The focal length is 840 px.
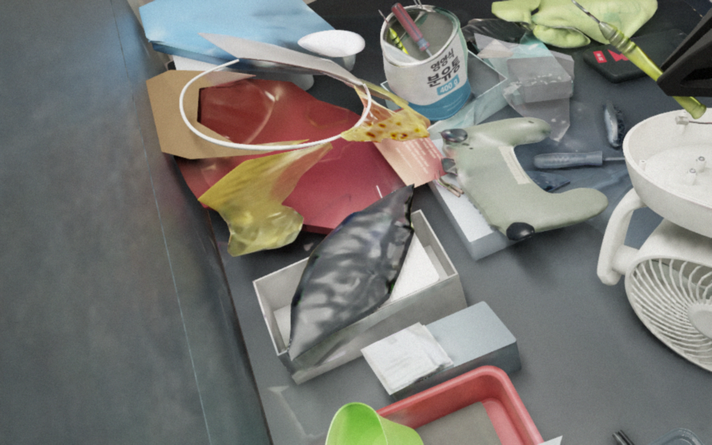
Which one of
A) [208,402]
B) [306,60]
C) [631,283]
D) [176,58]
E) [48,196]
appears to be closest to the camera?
[48,196]

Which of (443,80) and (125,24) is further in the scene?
(125,24)

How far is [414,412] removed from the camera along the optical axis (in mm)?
793

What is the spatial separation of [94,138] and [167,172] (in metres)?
0.252

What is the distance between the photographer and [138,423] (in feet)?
1.637

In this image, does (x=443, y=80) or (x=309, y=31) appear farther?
(x=309, y=31)

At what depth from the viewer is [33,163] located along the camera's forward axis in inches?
20.03

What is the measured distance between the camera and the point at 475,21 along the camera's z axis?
3.610ft

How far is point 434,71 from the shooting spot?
93.7cm

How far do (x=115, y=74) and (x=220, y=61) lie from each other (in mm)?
224

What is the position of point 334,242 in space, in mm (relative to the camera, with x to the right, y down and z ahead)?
(-23, 20, 866)

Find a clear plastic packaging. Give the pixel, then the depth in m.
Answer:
(545,77), 0.976 m

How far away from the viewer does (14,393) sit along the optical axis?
1.191 ft

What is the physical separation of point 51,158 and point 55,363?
178mm

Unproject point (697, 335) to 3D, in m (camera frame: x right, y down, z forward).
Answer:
(0.301, 0.099, 0.741)

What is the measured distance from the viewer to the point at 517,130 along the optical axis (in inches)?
36.73

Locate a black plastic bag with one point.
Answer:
(330, 299)

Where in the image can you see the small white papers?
(396, 369)

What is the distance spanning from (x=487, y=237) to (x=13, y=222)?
1.811ft

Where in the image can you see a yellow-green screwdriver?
(633,48)

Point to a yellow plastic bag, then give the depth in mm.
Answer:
[261, 208], 909 mm

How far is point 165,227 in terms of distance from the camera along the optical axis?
2.610 ft
